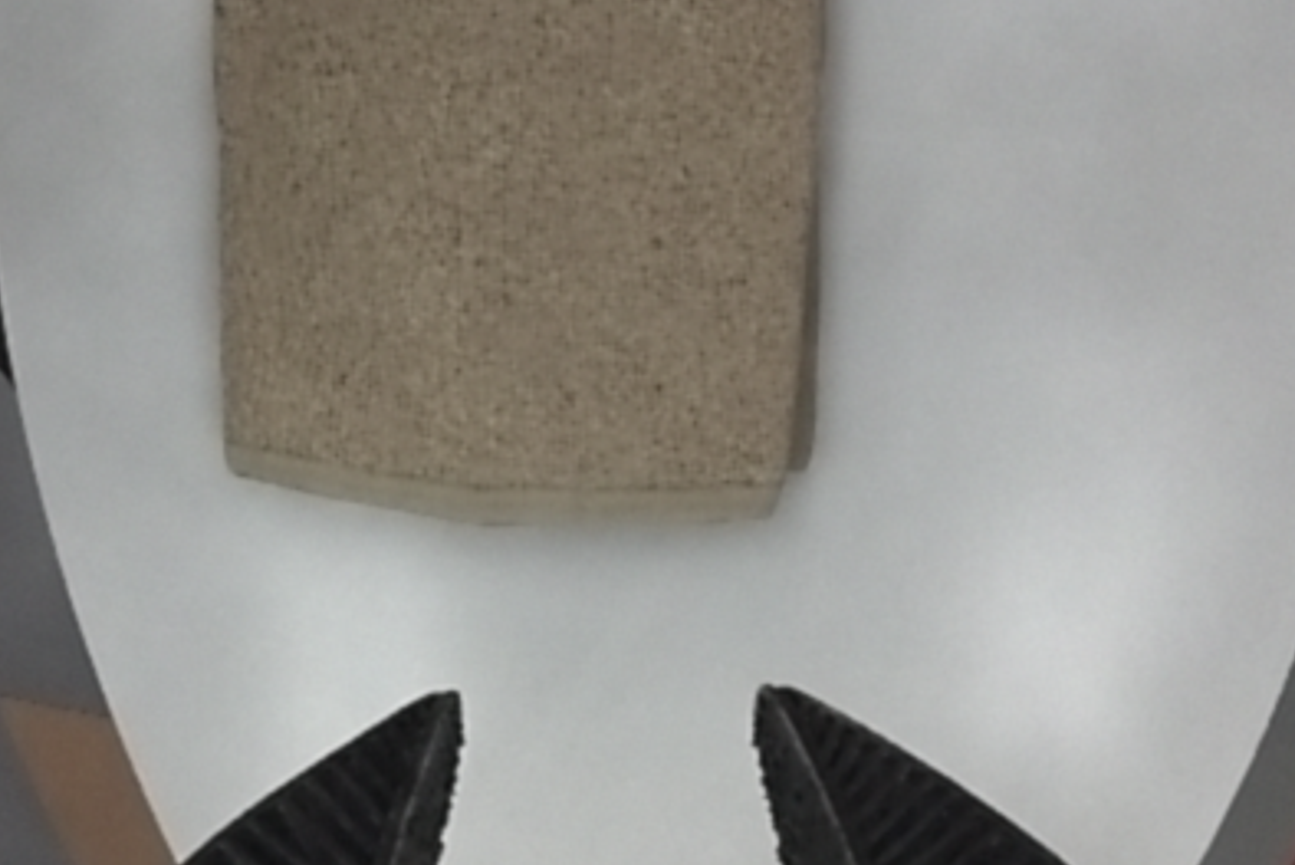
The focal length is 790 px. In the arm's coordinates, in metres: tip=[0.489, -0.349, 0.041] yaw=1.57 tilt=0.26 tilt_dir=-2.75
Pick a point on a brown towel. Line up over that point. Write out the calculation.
Brown towel: pixel (468, 4)
Spot straight below the gripper: (629, 442)
Offset right in the image: about -0.044 m
Offset up in the image: about 0.124 m
Image right, in the arm's axes = (cos(yaw), sin(yaw)) = (cos(1.57), sin(1.57)) = (0.001, 1.000)
Image up, in the arm's axes = (-sin(yaw), cos(yaw)) = (-1.000, 0.001)
Move = offset right * image right + offset up * image up = -0.044 * (0.001, 1.000) + 0.124 * (-1.000, 0.001) = (-0.124, -0.044) m
Goal = tip + move = (0.489, -0.349) + (-0.124, -0.044) = (0.365, -0.393) m
Distance to move = sqrt((-0.124)^2 + (-0.044)^2) = 0.132 m
Lined up before moving (within 0.02 m)? 0.132 >= 0.02, so no
